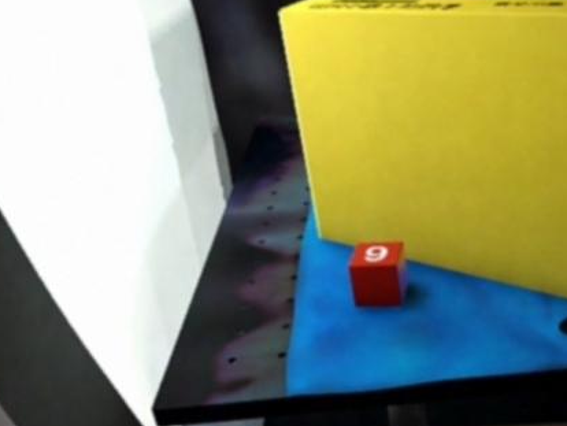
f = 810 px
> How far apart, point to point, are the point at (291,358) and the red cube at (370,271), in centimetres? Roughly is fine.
7 centimetres
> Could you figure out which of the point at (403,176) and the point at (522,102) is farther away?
the point at (403,176)
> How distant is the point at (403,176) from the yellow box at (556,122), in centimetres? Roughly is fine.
12 centimetres
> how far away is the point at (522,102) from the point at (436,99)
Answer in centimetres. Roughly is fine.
6 centimetres
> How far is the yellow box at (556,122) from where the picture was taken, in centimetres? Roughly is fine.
42 centimetres
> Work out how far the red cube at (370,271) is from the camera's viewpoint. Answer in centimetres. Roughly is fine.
48 centimetres
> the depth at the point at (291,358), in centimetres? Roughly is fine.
46 centimetres
